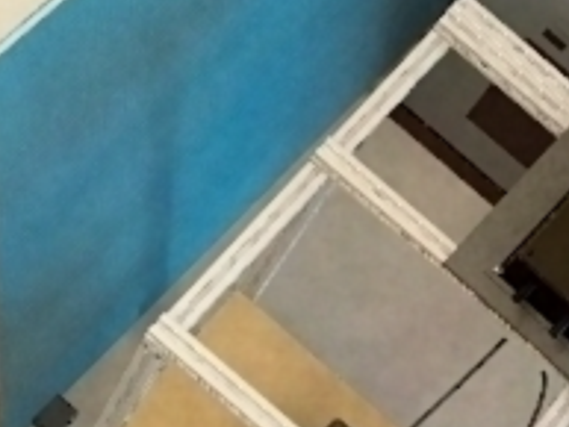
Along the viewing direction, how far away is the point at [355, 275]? 2.18 metres
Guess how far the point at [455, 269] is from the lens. 1.53 metres
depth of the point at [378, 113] 1.60 metres
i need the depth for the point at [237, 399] 1.46 metres
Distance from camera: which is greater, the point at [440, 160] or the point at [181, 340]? the point at [440, 160]
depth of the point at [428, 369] 2.16 metres
